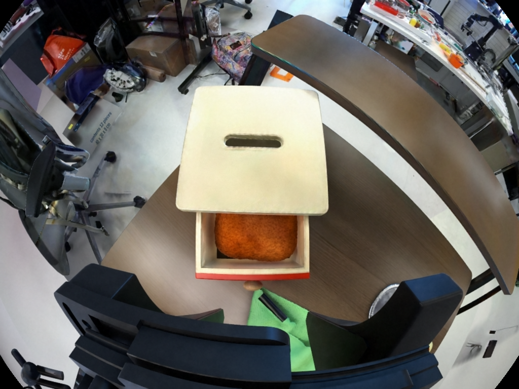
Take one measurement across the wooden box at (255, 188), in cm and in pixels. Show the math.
True size ≈ 14.8 cm
Edges: (177, 188), (327, 188)
Size in the image = 327 - 177 = 150 px
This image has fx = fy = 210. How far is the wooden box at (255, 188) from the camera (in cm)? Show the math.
Depth = focal length · true size / size in the image = 210 · 14.8 / 150 = 20.7 cm
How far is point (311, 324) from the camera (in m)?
0.120
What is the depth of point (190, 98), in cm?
119.9
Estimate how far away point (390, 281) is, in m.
0.280
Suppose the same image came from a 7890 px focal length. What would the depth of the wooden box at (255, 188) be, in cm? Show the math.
Depth = focal length · true size / size in the image = 7890 · 14.8 / 150 = 778.5 cm
